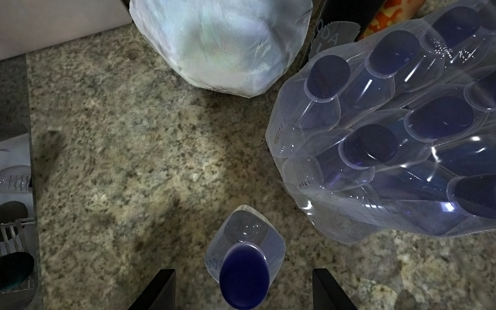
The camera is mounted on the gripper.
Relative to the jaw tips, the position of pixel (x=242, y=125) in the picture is higher.
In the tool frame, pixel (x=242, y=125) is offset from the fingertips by 0 inches to the left, 5 inches up and 9 inches forward.
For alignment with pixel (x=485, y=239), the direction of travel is right.
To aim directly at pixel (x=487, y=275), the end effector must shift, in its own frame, down.
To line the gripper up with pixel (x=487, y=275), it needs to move 14 inches to the right.
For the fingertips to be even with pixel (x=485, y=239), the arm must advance 7 inches.
